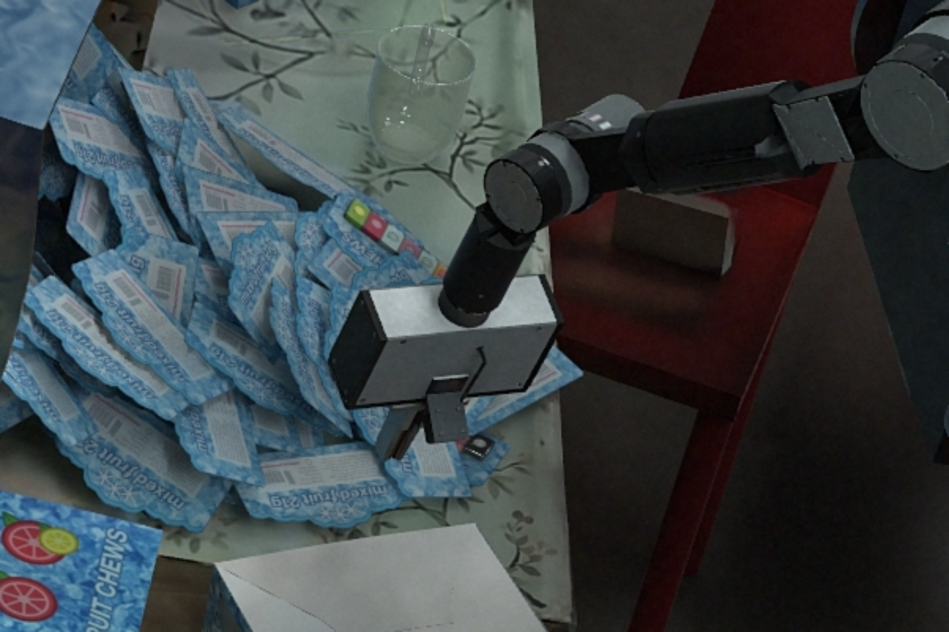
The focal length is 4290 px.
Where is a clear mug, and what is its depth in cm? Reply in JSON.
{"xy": [437, 63], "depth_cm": 365.4}
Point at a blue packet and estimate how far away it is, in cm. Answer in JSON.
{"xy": [70, 126], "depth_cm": 333.5}
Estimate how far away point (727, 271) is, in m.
4.11
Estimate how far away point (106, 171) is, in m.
3.35
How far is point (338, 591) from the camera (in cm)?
306.4
